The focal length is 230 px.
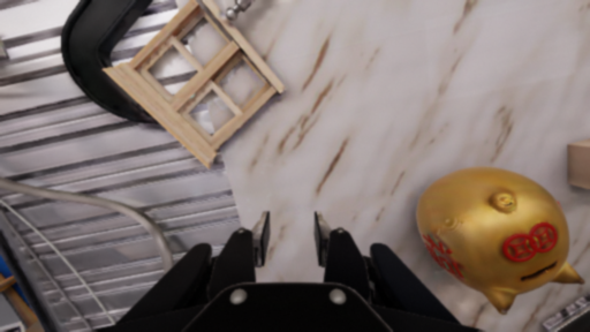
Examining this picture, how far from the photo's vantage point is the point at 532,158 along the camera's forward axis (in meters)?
0.314

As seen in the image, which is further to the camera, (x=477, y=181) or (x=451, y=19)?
(x=451, y=19)

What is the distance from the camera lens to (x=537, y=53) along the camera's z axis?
0.930 ft

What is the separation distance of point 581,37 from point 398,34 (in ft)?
0.739

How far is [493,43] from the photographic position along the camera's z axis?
0.921 feet

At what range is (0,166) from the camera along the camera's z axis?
315 mm

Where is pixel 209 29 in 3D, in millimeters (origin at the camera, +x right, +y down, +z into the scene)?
(-104, -165, 276)

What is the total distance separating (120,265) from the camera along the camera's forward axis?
363 millimetres

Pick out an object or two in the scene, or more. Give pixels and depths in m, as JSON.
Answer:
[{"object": "golden piggy bank", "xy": [512, 239], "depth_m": 0.210}]

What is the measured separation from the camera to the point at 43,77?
0.289 m

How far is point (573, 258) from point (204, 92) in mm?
590

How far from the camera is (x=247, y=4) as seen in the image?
0.247 meters

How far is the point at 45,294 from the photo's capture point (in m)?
0.362

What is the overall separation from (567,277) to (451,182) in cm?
13.5

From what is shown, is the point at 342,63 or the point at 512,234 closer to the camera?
the point at 512,234

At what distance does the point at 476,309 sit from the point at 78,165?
2.131 feet

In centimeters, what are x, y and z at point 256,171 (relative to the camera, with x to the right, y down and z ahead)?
(-5.4, 0.7, 31.7)
